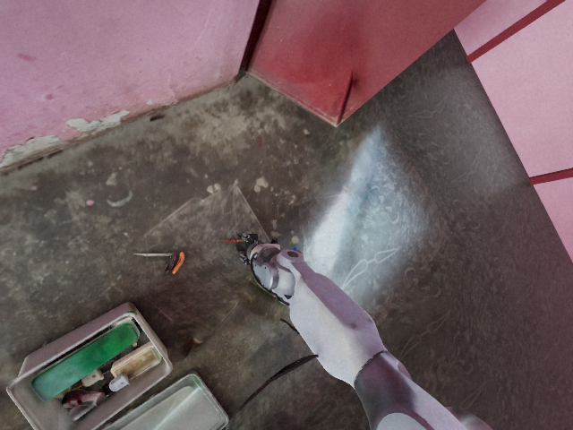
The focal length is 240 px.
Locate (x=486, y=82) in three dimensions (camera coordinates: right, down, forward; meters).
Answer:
(1.334, -0.880, 1.583)

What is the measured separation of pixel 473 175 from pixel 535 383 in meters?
1.242

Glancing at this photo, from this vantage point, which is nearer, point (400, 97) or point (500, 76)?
point (400, 97)

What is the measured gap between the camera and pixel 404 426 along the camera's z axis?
23.8 centimetres

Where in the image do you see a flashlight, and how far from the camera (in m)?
[90, 399], 0.552 m

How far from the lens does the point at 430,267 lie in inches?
45.17

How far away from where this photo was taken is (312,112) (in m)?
0.924

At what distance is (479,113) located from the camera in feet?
5.040

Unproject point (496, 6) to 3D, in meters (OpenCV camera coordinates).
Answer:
(1.216, -1.205, 1.375)

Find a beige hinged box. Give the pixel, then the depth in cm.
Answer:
(145,354), 61.4 cm

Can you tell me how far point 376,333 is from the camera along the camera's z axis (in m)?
0.352

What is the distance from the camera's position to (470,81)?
5.079ft

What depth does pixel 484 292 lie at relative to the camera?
128.9cm

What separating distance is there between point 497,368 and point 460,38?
1.990 m

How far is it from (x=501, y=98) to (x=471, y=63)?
1.022ft

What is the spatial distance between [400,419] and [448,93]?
1.740 m

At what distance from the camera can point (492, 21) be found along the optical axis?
4.641 feet

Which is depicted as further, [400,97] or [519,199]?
[519,199]

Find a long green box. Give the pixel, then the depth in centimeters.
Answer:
(116, 337), 58.4 centimeters

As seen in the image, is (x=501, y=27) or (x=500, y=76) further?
(x=500, y=76)
